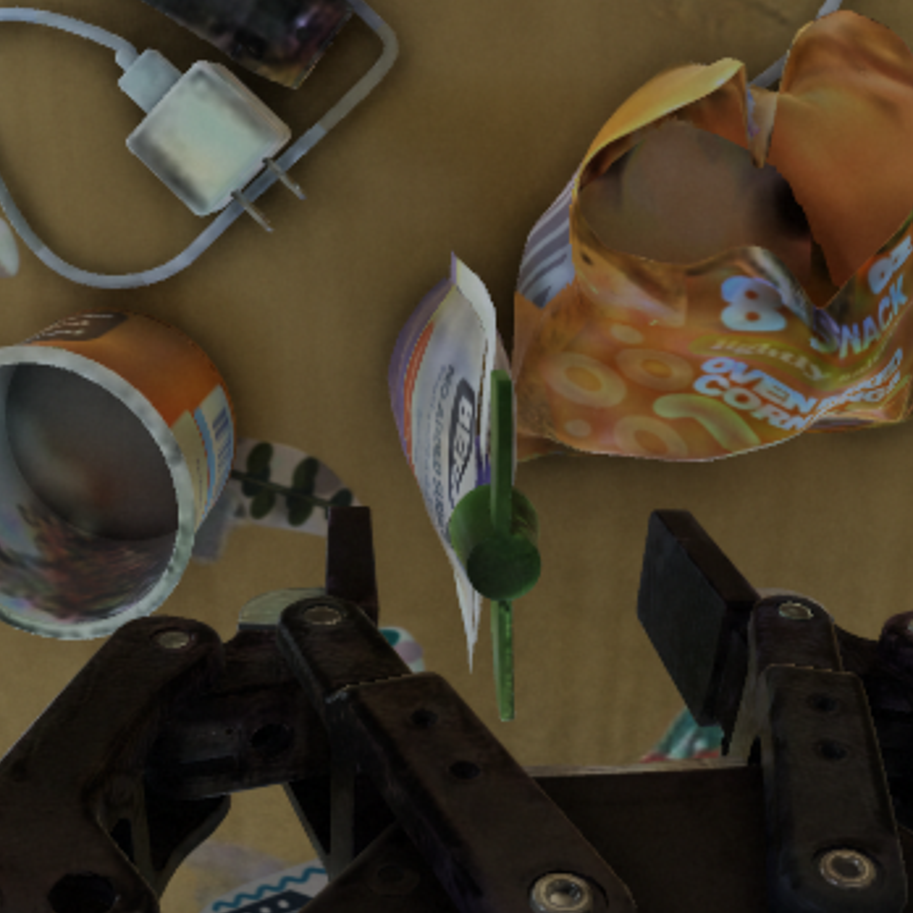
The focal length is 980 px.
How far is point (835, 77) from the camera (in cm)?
19.1
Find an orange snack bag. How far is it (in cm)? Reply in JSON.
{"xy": [709, 295], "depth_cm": 19.7}
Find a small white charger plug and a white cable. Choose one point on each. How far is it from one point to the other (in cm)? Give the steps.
Small white charger plug: at (213, 114), depth ≈ 24.1 cm
White cable: at (145, 80), depth ≈ 24.7 cm
Difference across the image ≈ 2.4 cm
Depth difference = 24.7 - 24.1 = 0.6 cm
Straight-line distance = sqrt(difference across the image^2 + depth difference^2) = sqrt(2.4^2 + 0.6^2) = 2.5 cm
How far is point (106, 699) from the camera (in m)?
0.103
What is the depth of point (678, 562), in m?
0.150
